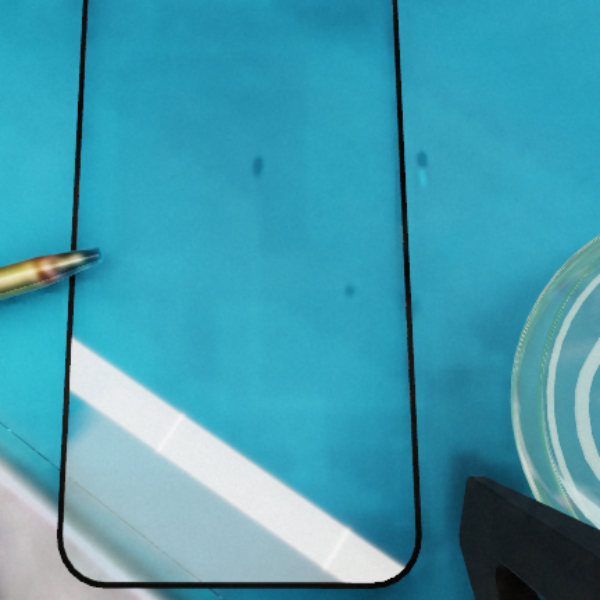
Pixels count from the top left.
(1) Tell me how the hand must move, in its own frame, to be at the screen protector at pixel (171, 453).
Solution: Left: 0.012 metres, then up: 0.001 metres, then forward: 0.015 metres.
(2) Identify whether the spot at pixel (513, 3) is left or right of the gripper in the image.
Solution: Right.
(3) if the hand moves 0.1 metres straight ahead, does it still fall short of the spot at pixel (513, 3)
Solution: No.
